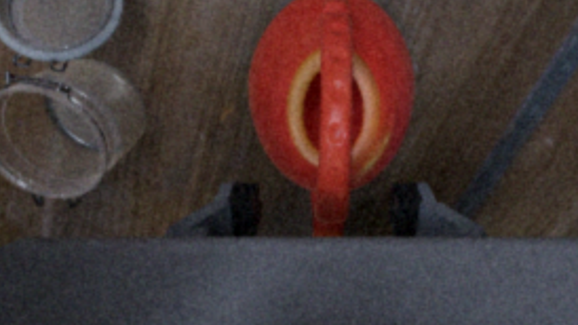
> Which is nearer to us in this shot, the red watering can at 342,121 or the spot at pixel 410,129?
Closer: the red watering can at 342,121
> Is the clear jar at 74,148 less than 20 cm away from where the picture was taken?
No
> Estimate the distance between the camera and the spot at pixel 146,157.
Its depth is about 36.5 cm.
